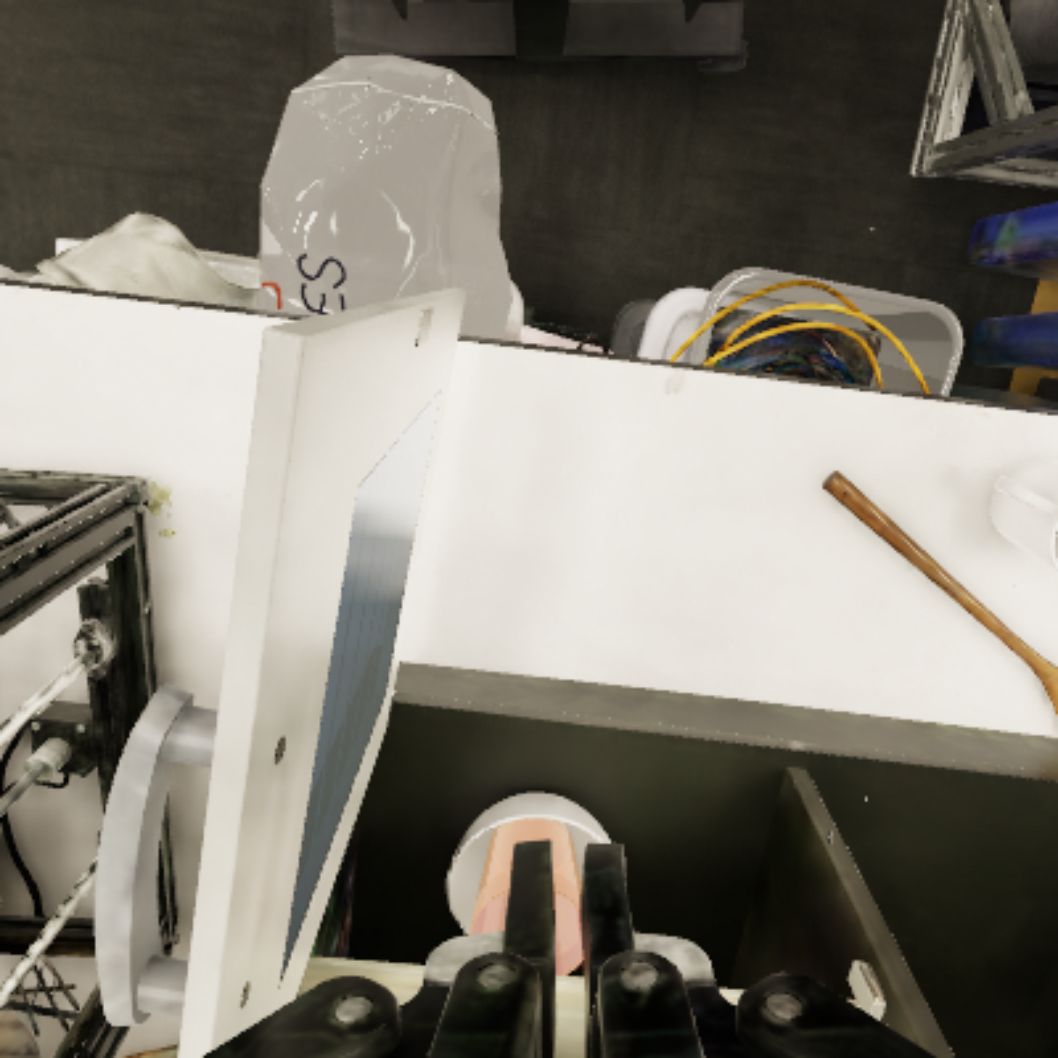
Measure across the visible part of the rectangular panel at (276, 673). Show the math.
True size ≈ 20.6 cm
Endpoints: (162, 1015), (401, 299)
Size in the image = √((401 - 162)² + (1015 - 299)²) = 755 px
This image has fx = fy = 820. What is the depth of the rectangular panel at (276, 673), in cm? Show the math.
Distance = focal length · true size / size in the image = 820 · 20.6 / 755 = 22.4 cm
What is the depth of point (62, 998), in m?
0.71
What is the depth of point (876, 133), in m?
1.33
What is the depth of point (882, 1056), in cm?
9.7
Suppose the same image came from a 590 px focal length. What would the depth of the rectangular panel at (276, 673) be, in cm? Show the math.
Distance = focal length · true size / size in the image = 590 · 20.6 / 755 = 16.1 cm
